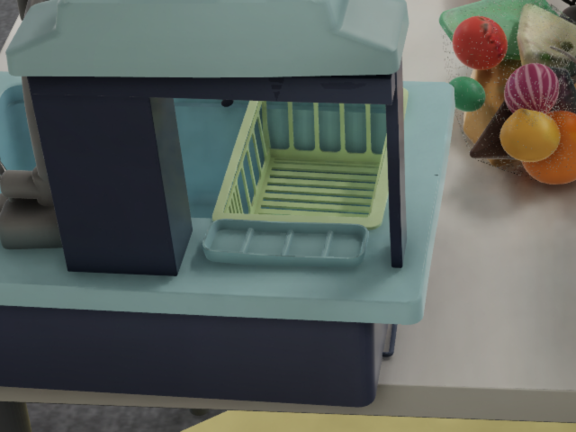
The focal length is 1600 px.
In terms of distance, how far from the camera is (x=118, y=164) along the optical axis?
108.1 cm

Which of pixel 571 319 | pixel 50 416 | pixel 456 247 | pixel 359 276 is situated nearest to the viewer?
pixel 359 276

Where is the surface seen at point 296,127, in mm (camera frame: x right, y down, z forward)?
(7, -74, 1330)

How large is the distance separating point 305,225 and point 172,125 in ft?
0.423

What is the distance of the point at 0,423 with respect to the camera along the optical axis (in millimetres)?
1311

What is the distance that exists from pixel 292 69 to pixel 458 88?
399mm

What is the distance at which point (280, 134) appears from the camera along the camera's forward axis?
1335 millimetres

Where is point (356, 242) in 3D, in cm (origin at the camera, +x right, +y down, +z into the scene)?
(4.9, 1.9, 115.0)

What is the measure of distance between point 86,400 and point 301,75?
366mm

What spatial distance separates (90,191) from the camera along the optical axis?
3.609ft

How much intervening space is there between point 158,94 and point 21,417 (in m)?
0.406

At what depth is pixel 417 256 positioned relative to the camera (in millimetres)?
1135

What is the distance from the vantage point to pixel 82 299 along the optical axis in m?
1.140

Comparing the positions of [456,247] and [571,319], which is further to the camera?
[456,247]

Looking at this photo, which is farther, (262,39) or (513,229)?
(513,229)

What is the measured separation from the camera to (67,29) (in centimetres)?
100.7

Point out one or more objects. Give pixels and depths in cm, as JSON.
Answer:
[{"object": "toy dish rack", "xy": [381, 192], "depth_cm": 119.4}]

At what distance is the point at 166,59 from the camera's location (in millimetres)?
1011
